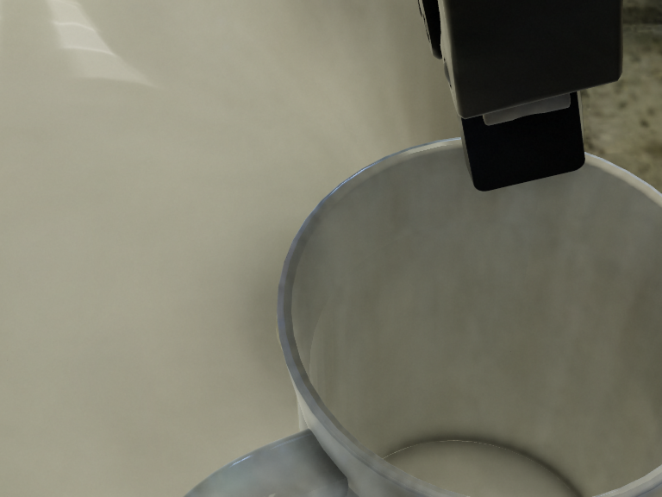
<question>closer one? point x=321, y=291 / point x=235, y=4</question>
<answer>I'd say point x=321, y=291.</answer>
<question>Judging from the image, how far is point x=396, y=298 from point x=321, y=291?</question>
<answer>They're about 1.4 in apart.</answer>
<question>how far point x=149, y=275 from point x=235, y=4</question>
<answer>Just about 4.8 in.</answer>
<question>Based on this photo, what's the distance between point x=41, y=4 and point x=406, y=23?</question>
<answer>~6.1 in</answer>
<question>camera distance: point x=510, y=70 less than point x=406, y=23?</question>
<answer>Yes</answer>
